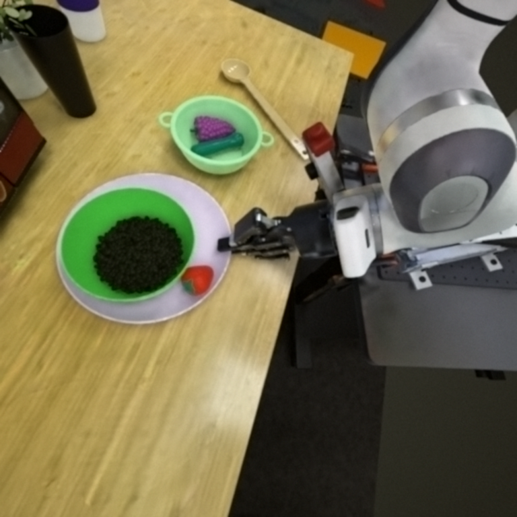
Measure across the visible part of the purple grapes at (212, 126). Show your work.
Physical size ≈ 8.0 cm
Opposite edges: (189, 131), (229, 123)
Apparent size = √((229 − 189)² + (131 − 123)²) = 41 px
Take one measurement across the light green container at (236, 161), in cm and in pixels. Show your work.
Physical size ≈ 15.5 cm
Opposite edges: (191, 98), (243, 165)
Apparent size = √((243 − 191)² + (165 − 98)²) = 85 px
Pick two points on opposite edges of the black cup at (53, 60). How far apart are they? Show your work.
Physical size ≈ 7.2 cm
Opposite edges: (37, 71), (76, 45)
Apparent size = √((76 − 37)² + (71 − 45)²) = 47 px
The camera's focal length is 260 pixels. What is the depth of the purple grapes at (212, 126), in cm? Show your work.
Distance = focal length × physical size / apparent size = 260 × 8.0 / 41 = 50.7 cm
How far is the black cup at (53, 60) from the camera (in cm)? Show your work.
Distance = focal length × physical size / apparent size = 260 × 7.2 / 47 = 39.8 cm
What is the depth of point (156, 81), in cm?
54.3
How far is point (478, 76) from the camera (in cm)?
21.6
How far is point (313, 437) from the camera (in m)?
1.061
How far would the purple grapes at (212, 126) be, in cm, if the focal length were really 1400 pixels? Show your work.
Distance = focal length × physical size / apparent size = 1400 × 8.0 / 41 = 273.2 cm
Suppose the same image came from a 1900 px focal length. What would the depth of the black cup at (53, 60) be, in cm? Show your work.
Distance = focal length × physical size / apparent size = 1900 × 7.2 / 47 = 291.1 cm
